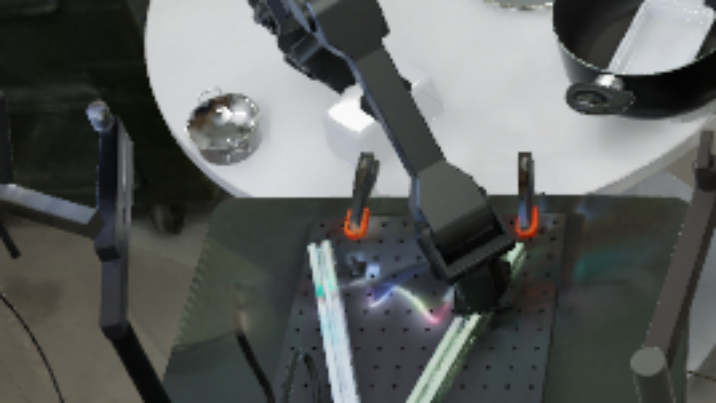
**What's the distance from my viewpoint to the large black pot near <597, 9>? No need to be exact. Don't use digits.**
Two hundred sixty-six centimetres.

**how far away is point <212, 14> from the camera in this shot
No need to be exact. Don't use digits.**
Two hundred eighty-six centimetres.

**am i right that point <418, 334> is further from camera than point <303, 84>**
No.

**How far into the scene is point <22, 134>, counting from the camera? No need to be exact. Don't use digits.**
Three hundred forty-eight centimetres.

**need distance the large black pot near <597, 9> to point <546, 158>
No need to be exact. Don't use digits.**
Twenty-four centimetres.

**I'd like the distance from the camera to point <204, 148>. No need to be exact. Don't use digits.**
Two hundred sixty-four centimetres.

**Depth reading at point <388, 238>? No need to be exact. Don't use digits.**
Two hundred thirty-seven centimetres.

**Need depth of point <546, 158> from the camera. No need to be exact. Don't use digits.**
Two hundred fifty-four centimetres.

